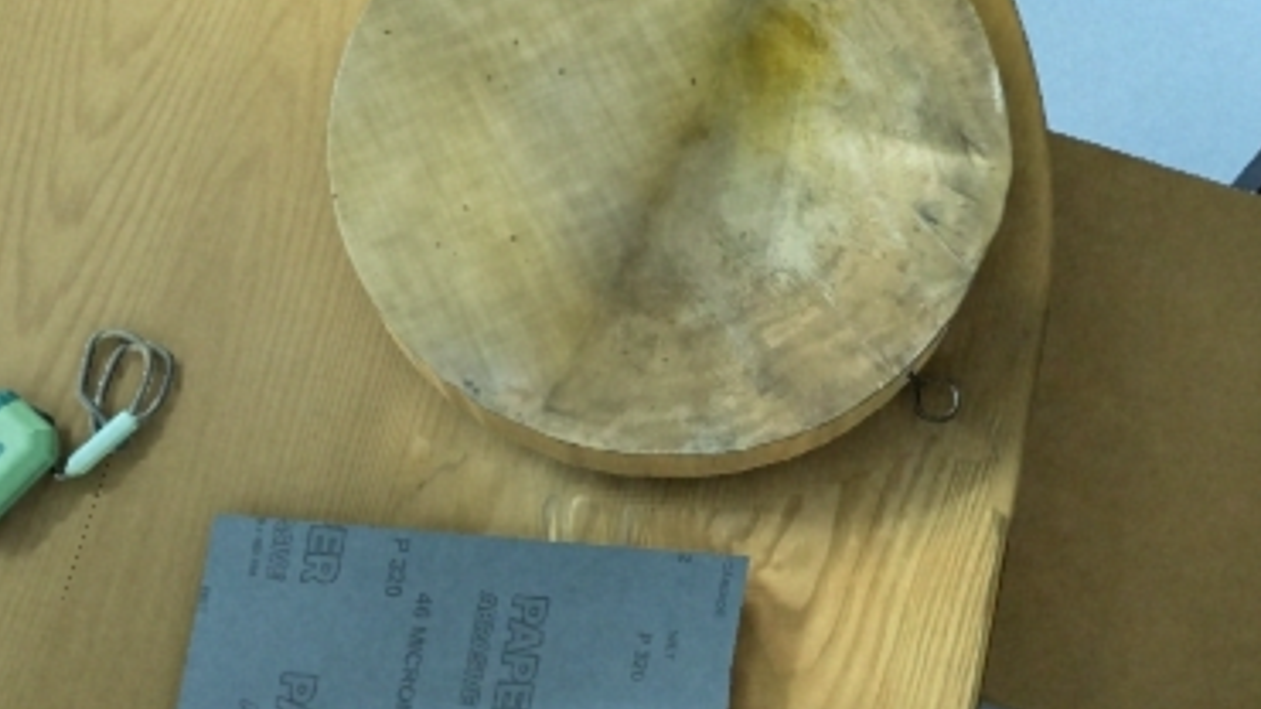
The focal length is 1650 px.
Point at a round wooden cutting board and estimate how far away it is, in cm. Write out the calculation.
Location: (748, 233)
Edges: (341, 234), (998, 78)
Span in pixels = √((998 − 341)² + (234 − 78)²) = 675 px
Physical span ≈ 30.2 cm
Depth = focal length × physical span / span in pixels = 1650 × 30.2 / 675 = 73.8 cm
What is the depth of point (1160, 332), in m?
1.102
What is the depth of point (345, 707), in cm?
70.1
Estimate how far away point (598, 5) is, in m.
0.760
